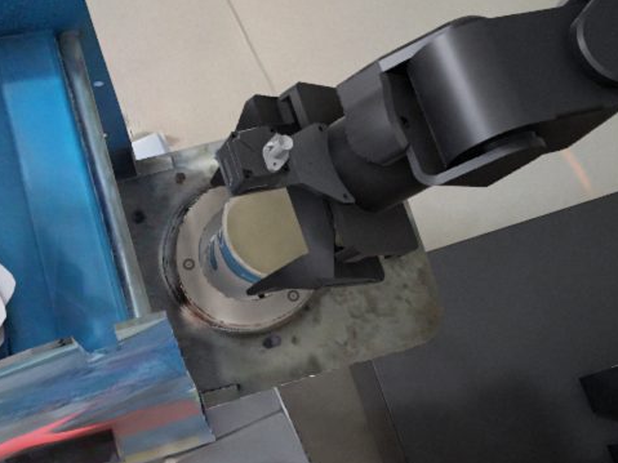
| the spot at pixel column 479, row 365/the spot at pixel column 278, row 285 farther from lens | the spot at pixel column 479, row 365 |
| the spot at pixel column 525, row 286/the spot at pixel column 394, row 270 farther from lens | the spot at pixel column 525, row 286 |
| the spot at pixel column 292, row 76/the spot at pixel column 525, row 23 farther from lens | the spot at pixel column 292, row 76 |
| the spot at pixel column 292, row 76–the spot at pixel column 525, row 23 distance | 121.8 cm |
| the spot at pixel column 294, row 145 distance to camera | 47.7 cm |
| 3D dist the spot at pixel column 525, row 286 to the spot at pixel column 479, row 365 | 13.2 cm |
